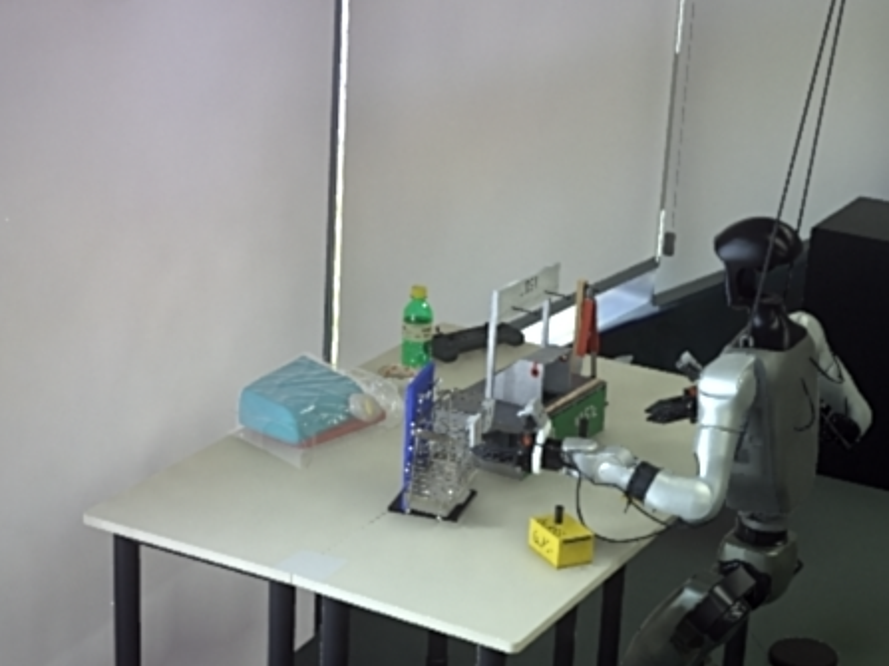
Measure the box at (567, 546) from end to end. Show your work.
True span ≈ 11.6 cm
Endpoints: (534, 517), (588, 564)
Apparent span = √((588 - 534)² + (564 - 517)²) = 72 px
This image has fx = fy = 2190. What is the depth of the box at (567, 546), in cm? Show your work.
Distance from the camera = focal length × true span / apparent span = 2190 × 11.6 / 72 = 352.8 cm
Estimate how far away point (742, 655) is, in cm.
438.9
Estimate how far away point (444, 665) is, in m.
4.731
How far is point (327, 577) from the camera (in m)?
3.364
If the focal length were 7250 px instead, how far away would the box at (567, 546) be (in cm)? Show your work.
Distance from the camera = focal length × true span / apparent span = 7250 × 11.6 / 72 = 1168.1 cm
